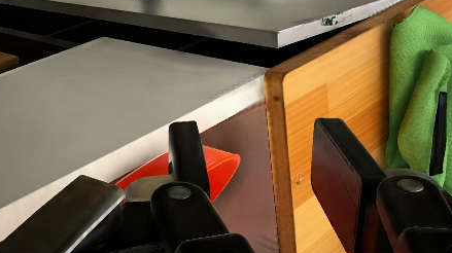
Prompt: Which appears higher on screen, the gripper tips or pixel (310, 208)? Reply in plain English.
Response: In the image, the gripper tips appear higher than pixel (310, 208).

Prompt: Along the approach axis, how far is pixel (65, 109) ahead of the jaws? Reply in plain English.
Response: 131 millimeters or so.

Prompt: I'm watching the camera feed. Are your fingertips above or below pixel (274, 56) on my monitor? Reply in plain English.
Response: In the photo, the fingertips are below pixel (274, 56).

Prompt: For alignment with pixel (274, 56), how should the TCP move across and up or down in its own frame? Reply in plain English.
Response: Shift 95 millimeters to the right and 92 millimeters down.

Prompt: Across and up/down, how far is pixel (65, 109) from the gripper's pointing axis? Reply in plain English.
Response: In the gripper's own frame, pointing the fingers straight at pixel (65, 109) calls for a shift of 71 millimeters to the left and 38 millimeters down.

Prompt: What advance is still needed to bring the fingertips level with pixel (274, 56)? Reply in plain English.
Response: Around 406 millimeters forward.

